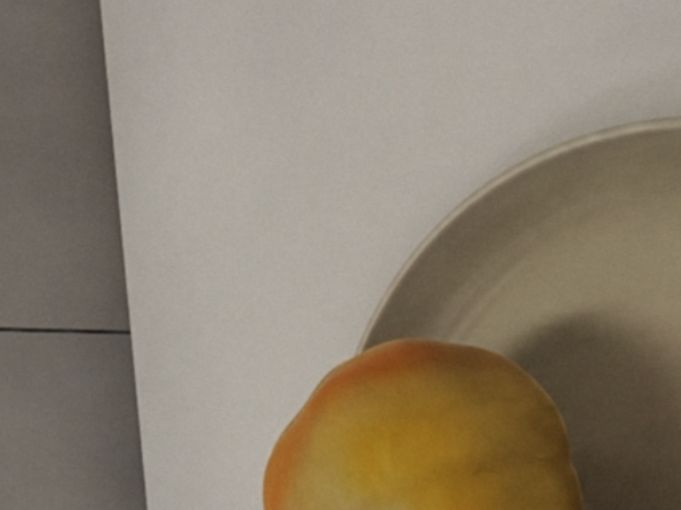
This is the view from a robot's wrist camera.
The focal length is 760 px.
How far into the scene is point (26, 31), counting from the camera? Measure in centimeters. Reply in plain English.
Around 43.5 cm.

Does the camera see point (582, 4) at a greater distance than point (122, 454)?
No

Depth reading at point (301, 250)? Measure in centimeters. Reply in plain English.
I'd say 30.1 cm.

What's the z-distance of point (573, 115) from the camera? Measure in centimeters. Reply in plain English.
The depth is 21.0 cm.

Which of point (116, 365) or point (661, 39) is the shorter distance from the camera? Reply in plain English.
Point (661, 39), I think.

